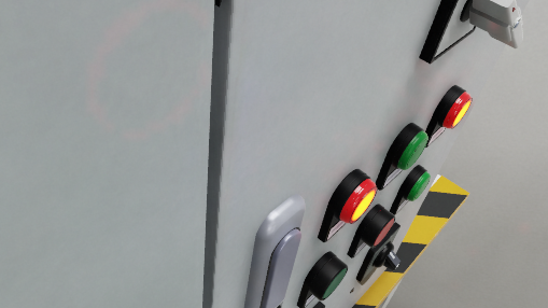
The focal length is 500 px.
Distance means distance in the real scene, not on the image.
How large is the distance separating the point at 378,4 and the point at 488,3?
7.6 cm

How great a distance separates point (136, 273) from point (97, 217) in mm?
36

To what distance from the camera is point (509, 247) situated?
0.96 metres

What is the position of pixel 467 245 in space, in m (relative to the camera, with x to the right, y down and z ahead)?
(0.405, 0.190, 1.030)

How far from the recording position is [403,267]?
629 millimetres

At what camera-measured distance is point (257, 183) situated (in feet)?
0.59

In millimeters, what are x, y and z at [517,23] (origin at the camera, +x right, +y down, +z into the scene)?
(111, -60, 226)

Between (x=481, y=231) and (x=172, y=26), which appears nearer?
(x=172, y=26)

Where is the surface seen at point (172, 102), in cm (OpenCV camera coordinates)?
(-2.4, -1.2, 11.8)

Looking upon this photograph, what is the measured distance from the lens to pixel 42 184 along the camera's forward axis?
0.10 metres

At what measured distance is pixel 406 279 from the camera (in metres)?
1.21

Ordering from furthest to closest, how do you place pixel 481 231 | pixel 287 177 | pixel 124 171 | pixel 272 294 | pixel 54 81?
pixel 481 231 → pixel 272 294 → pixel 287 177 → pixel 124 171 → pixel 54 81

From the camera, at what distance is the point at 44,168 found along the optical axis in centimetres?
9.9

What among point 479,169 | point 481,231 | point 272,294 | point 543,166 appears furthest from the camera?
point 481,231

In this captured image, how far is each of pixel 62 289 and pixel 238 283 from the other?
110 millimetres

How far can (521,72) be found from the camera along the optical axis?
78.3 centimetres

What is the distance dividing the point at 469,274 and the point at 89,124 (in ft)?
3.62

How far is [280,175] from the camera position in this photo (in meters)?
0.19

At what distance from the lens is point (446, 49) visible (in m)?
0.25

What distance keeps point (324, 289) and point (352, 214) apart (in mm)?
74

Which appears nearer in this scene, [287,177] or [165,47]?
[165,47]

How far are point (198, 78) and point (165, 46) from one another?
0.02 meters

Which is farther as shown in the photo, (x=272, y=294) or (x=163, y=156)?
(x=272, y=294)
